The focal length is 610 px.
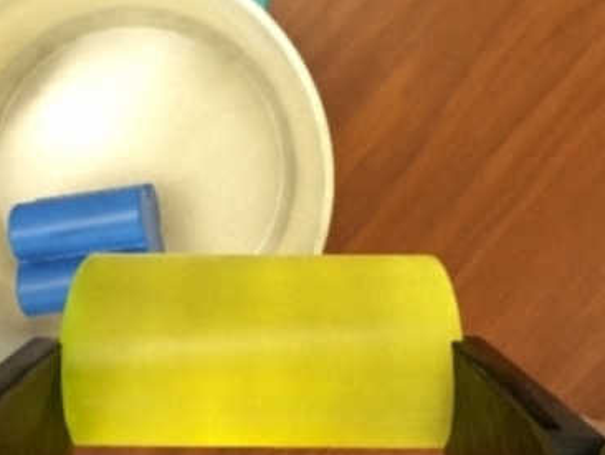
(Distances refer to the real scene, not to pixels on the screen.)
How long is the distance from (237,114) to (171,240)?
0.050 metres

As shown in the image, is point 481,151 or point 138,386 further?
point 481,151

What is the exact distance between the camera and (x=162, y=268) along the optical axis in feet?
0.315

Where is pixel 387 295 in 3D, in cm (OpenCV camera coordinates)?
(1.2, 1.0, 9.4)

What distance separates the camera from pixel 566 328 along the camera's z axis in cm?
23.5

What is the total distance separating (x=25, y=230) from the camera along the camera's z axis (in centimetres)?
17.7

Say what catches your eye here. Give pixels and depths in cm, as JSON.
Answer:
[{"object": "yellow cylinder", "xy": [333, 361], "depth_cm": 9.0}]

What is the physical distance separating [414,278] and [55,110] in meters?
0.159

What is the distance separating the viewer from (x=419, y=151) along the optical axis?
0.222 meters

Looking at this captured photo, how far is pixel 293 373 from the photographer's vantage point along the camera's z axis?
3.54 inches

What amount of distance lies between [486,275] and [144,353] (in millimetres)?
167

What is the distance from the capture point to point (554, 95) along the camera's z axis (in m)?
0.223

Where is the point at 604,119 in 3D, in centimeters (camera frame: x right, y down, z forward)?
(10.9, -4.0, 22.6)

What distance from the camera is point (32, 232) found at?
177 mm

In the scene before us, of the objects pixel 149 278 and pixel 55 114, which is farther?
pixel 55 114

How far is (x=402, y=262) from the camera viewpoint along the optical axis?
0.101 m

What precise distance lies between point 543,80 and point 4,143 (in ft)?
0.637
